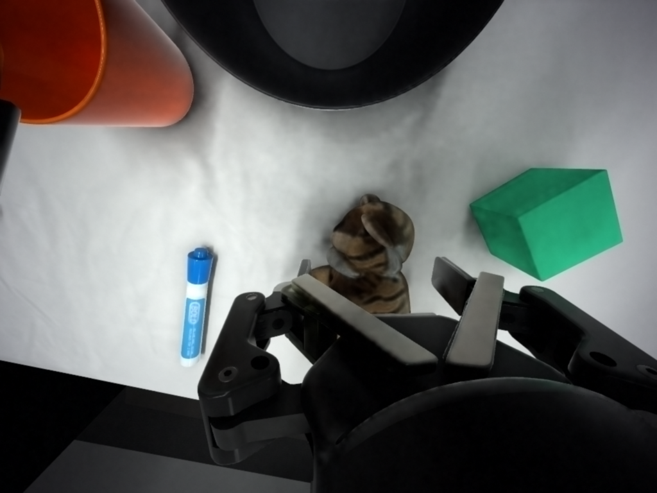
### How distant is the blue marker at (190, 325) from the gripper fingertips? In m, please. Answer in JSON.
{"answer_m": 0.169}

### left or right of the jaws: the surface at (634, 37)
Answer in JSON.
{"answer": "right"}

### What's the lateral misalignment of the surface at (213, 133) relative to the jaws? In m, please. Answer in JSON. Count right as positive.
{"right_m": -0.116}

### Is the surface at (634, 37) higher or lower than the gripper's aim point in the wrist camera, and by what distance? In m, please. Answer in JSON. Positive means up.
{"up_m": 0.150}

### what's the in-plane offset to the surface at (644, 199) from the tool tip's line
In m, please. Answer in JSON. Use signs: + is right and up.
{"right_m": 0.235, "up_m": 0.041}

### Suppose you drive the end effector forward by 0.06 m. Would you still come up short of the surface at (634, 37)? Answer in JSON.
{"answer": false}

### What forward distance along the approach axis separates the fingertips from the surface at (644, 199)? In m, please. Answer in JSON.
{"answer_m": 0.036}

